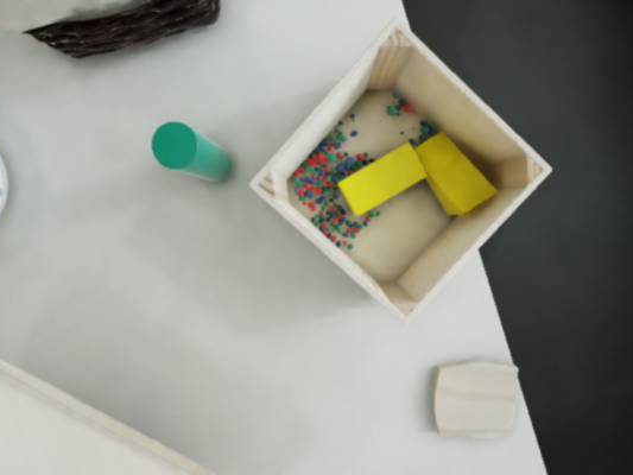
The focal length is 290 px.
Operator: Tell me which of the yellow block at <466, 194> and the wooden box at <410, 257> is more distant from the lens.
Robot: The wooden box.
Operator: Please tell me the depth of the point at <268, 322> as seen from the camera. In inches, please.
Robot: ~9.9 inches.
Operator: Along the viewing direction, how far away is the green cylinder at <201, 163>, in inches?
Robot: ~7.6 inches.
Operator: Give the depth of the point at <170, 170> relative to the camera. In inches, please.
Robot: ~9.7 inches.
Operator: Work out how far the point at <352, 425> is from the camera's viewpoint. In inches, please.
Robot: ~10.0 inches.
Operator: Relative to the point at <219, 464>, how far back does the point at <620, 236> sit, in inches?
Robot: ~8.0 inches.
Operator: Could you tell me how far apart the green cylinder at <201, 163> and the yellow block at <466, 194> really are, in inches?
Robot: ~7.1 inches.
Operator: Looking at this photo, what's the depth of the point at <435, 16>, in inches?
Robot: ~18.2 inches.
